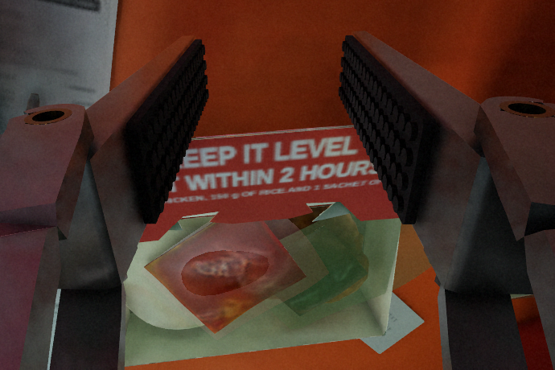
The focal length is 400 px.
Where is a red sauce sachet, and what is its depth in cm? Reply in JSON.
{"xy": [238, 270], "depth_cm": 23.6}
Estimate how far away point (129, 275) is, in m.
0.245
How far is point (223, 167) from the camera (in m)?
0.122
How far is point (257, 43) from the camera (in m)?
0.229
